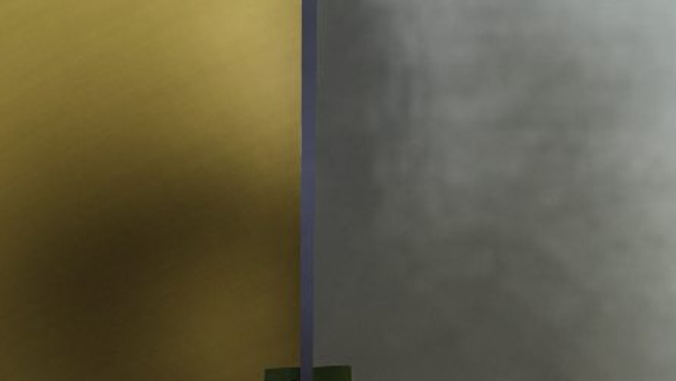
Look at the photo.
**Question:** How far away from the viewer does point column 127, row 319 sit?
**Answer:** Point column 127, row 319 lies at roughly 12.6 in from the camera.

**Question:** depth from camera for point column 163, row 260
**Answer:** The z-distance from the camera to point column 163, row 260 is 12.3 in.

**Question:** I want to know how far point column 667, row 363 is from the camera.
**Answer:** Looking through the camera, point column 667, row 363 is about 11.4 in away.

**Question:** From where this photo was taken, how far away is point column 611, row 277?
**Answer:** From the lens, point column 611, row 277 is about 10.9 in away.

